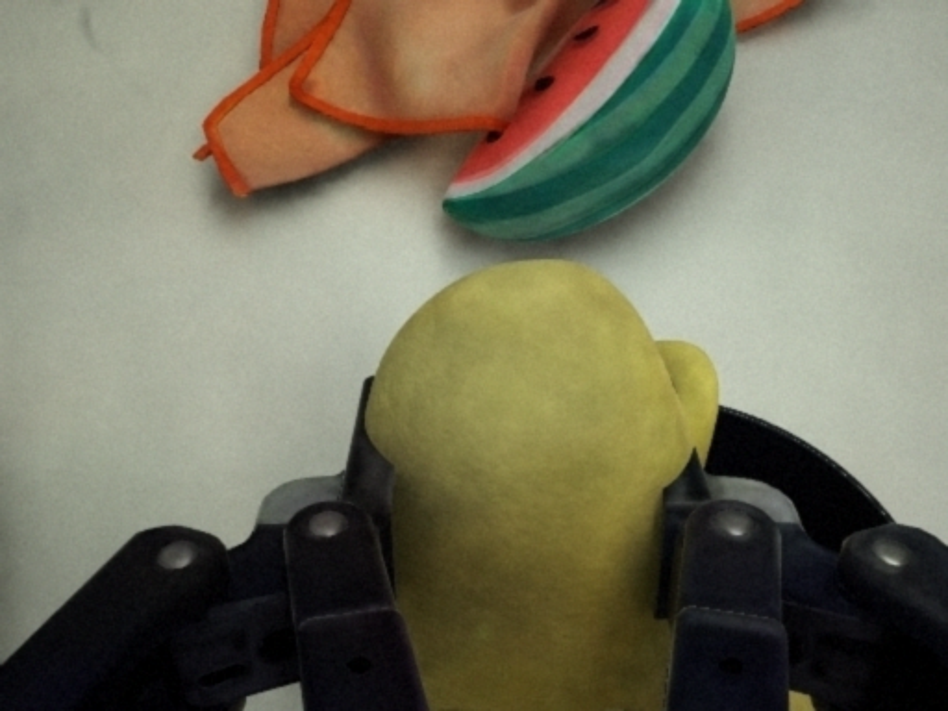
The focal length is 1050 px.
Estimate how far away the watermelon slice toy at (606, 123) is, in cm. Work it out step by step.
Physical size ≈ 5.7 cm
Edges: (538, 68), (671, 175)
Size in the image = √((671 - 538)² + (175 - 68)²) = 171 px
Distance from the camera = focal length × physical size / size in the image = 1050 × 5.7 / 171 = 35.0 cm
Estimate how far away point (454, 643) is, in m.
0.161
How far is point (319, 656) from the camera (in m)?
0.109
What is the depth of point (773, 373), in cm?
32.4
